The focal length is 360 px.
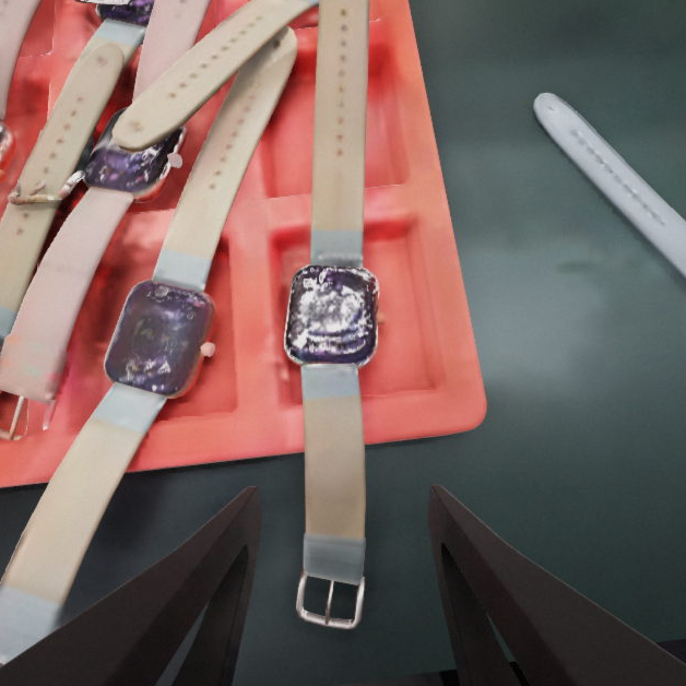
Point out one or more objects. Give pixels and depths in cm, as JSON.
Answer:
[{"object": "cream watch", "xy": [349, 319], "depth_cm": 13.3}]

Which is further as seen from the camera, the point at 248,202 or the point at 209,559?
the point at 248,202

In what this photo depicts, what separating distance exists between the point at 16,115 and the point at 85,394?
0.474ft

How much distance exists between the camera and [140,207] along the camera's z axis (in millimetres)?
160

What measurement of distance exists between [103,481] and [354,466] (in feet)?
0.268

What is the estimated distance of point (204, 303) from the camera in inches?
5.33

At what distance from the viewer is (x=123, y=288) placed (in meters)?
0.152

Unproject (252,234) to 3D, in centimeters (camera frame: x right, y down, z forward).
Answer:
(-3.6, -4.3, 14.2)

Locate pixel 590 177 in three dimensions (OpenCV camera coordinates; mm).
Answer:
(123, -82, 178)

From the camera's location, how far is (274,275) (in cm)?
14.3

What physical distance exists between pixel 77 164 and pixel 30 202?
0.074 ft

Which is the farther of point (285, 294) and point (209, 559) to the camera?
point (285, 294)

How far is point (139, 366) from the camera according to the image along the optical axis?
5.12 inches

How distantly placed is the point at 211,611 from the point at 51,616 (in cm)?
6.1

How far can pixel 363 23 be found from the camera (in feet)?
0.474

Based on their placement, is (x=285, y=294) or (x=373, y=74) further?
(x=373, y=74)

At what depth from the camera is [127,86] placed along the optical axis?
0.545 ft

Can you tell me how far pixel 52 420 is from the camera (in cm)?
12.7
